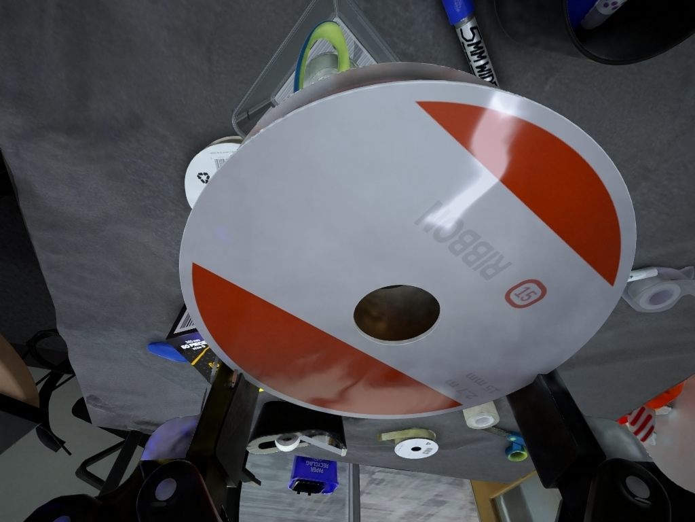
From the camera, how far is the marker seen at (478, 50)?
About 234 mm from the camera.
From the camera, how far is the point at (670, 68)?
About 254 mm from the camera.
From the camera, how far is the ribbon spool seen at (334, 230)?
About 61 mm from the camera.
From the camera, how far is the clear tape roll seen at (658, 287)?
About 362 mm from the camera.
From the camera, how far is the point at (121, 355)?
About 476 mm from the camera.
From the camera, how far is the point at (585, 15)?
About 191 mm from the camera.
